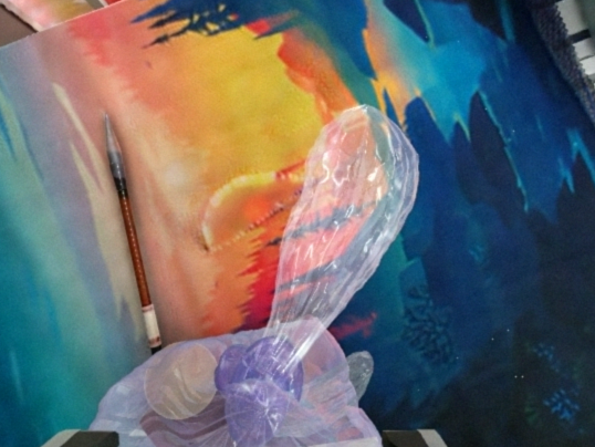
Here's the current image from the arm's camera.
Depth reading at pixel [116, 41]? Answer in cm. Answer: 24.1 centimeters.
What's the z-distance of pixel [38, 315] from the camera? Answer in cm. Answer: 23.4 centimeters.
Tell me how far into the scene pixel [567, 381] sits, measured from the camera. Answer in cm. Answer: 22.5 centimeters.
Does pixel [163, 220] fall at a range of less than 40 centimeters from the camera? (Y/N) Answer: Y.
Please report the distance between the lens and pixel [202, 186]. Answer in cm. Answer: 23.5 centimeters.
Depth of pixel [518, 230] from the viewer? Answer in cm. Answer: 23.0 centimeters.
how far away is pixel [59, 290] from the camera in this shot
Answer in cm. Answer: 23.4 centimeters.
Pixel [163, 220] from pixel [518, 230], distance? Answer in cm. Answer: 32.3 centimeters.
